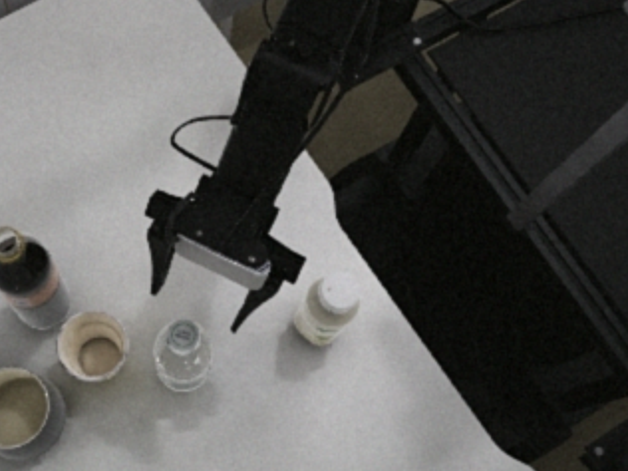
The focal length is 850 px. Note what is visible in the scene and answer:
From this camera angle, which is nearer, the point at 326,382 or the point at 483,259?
the point at 326,382

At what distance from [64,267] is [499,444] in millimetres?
906

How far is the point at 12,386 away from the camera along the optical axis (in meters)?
0.904

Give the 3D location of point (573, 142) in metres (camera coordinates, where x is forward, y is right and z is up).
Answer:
(1.106, 0.320, 0.116)

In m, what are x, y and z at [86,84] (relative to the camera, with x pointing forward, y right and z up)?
(1.038, -0.283, 0.188)

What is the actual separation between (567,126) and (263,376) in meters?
0.500

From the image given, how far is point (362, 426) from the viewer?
956 mm

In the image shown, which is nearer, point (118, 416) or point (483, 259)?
point (118, 416)

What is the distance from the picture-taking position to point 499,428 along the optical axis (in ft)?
5.076

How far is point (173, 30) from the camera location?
1079mm

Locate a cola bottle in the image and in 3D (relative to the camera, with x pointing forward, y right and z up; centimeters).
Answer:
(14, 269), at (74.6, -27.1, -3.1)

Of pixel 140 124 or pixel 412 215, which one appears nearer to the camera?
pixel 140 124

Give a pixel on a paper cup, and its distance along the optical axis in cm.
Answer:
(90, 336), 92.5 cm

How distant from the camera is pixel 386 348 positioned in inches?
38.91

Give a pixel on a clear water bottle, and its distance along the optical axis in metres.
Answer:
[175, 368], 0.816 metres

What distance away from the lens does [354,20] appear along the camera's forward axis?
2.137ft

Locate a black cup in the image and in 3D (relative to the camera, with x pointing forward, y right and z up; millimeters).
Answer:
[12, 416], at (895, -329, -198)

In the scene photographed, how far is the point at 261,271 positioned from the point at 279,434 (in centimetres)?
35.3

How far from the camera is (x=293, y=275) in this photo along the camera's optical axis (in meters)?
0.728

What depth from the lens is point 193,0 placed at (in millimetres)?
1097

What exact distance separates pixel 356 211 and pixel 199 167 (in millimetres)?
652
